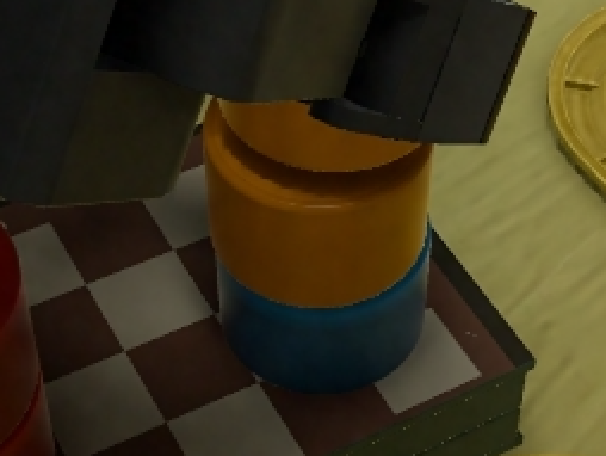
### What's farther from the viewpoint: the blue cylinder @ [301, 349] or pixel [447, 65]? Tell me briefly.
Probably the blue cylinder @ [301, 349].

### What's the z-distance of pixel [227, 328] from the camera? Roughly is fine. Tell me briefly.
43cm, roughly.

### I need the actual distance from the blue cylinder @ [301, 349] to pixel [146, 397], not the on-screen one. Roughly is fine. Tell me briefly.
Close to 4cm.

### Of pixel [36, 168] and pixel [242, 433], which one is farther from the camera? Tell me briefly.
Farther: pixel [242, 433]

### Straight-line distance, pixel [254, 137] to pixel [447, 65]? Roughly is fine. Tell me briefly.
Estimated: 10cm.

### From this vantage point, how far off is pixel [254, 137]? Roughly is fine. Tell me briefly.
Somewhere near 37cm.

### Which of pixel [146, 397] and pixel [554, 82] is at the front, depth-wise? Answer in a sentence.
I'd say pixel [146, 397].

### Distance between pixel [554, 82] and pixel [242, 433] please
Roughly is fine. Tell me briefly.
Roughly 19cm.

